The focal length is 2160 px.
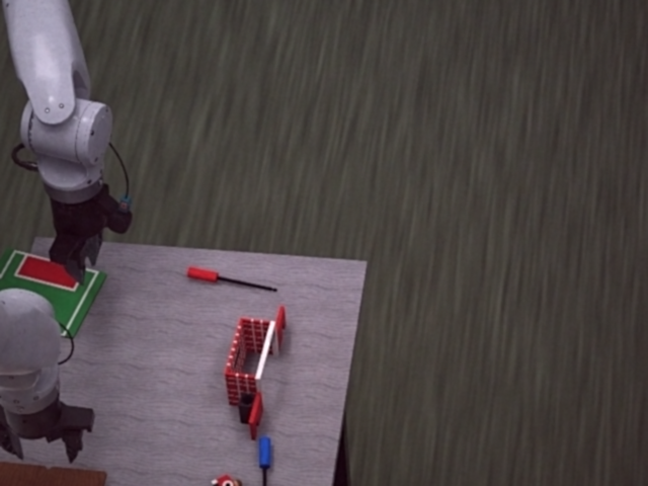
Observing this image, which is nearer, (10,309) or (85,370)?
(10,309)

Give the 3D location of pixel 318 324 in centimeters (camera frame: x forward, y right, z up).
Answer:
(284.7, -0.7, -10.7)

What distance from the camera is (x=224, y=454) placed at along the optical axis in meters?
2.723

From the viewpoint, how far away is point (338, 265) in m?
2.909

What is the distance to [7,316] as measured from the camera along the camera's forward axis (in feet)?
7.507

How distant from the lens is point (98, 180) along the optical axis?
272.3cm

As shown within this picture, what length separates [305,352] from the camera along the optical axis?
2.818m

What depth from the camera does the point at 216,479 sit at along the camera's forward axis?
268.0 centimetres

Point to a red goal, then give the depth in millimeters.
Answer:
[245, 387], 2732 millimeters

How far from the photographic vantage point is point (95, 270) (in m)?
2.920

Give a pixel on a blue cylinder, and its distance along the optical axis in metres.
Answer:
(265, 466), 2.697 metres

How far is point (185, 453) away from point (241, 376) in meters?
0.121

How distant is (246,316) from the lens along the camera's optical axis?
2861 millimetres

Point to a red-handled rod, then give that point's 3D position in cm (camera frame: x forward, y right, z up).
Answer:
(212, 278), at (289.1, -15.0, -4.8)

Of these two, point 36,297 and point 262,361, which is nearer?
point 36,297

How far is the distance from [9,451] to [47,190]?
331 millimetres

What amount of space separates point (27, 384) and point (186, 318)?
17.46 inches

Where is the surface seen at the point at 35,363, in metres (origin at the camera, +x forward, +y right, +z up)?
(2.381, -0.318, -0.133)

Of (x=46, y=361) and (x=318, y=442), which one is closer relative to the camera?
(x=46, y=361)

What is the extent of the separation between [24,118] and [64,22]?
5.29 inches
